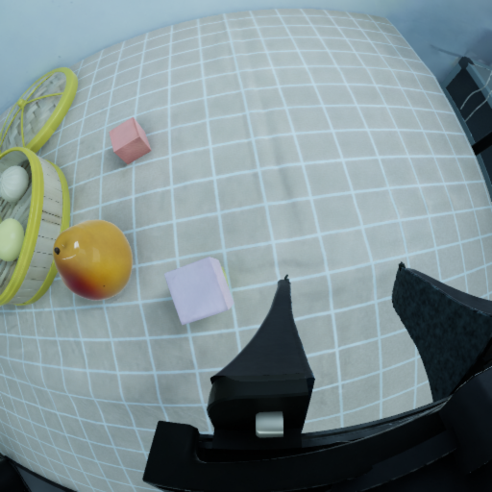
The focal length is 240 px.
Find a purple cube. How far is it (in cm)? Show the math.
Position in the image: (196, 298)
Endpoints: (190, 264), (208, 316)
Size in the image = √((208 − 190)² + (316 − 264)²) = 55 px
Physical size ≈ 3.7 cm
Distance from the camera = focal length × physical size / size in the image = 240 × 3.7 / 55 = 16.1 cm
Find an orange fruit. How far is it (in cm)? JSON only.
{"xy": [99, 246], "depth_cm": 18.0}
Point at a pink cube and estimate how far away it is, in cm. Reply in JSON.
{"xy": [134, 138], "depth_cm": 22.4}
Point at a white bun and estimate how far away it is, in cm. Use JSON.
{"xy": [12, 191], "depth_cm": 21.4}
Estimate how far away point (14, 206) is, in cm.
23.8
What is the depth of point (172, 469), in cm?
3.8
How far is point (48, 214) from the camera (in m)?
0.217
